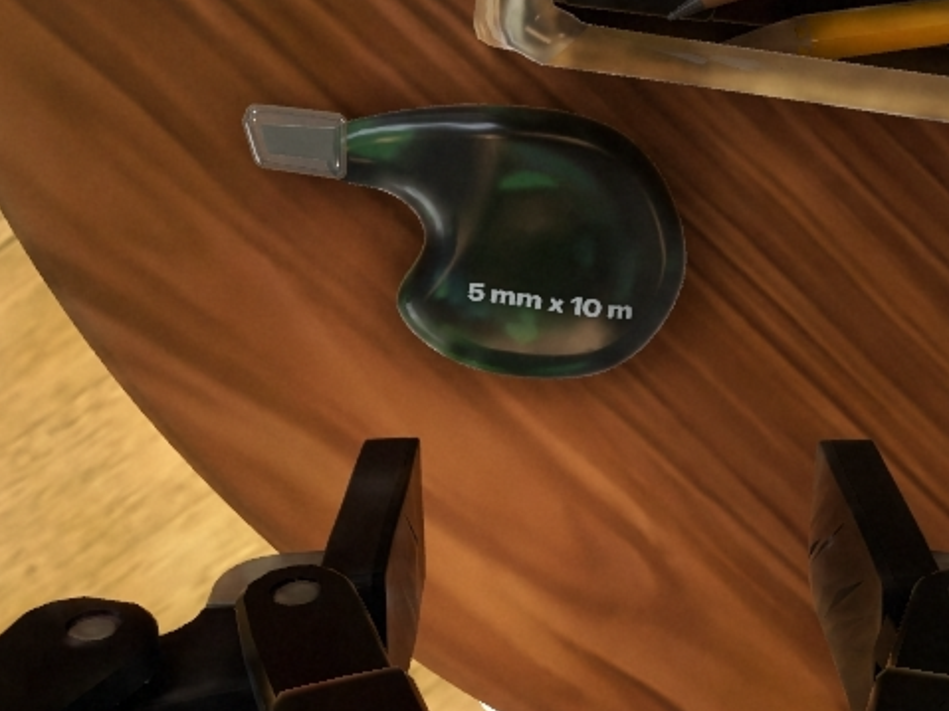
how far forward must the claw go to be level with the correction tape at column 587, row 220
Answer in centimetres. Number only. 8.0
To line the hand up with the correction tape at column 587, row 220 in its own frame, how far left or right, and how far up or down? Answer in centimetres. left by 0.2, up by 1.5
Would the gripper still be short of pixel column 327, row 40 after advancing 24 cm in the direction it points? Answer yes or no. No
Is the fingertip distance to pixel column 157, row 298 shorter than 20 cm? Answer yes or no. Yes
